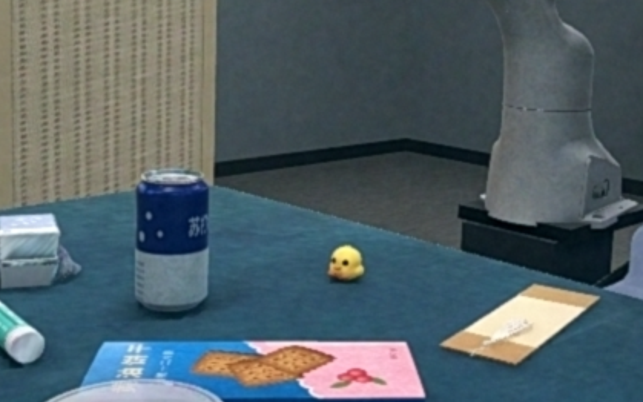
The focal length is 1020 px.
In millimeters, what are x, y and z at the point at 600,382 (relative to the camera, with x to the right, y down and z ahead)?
(216, 140, 781)

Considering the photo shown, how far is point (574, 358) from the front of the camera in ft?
2.725

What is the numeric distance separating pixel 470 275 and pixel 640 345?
234 millimetres

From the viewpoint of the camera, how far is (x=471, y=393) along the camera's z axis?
2.490 ft

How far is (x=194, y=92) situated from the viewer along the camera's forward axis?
81.32 inches

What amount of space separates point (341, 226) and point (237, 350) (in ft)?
1.806

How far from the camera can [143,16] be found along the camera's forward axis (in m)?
1.935

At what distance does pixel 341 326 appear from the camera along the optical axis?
2.951 ft

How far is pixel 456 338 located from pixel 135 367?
29.7cm

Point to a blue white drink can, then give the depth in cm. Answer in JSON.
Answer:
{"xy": [175, 287], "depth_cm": 91.3}

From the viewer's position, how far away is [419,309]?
0.947 m

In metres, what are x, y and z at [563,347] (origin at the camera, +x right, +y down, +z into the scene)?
(0.205, 0.124, 0.855)

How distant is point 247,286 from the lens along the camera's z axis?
100.8 centimetres

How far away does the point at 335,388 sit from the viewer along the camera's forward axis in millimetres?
650
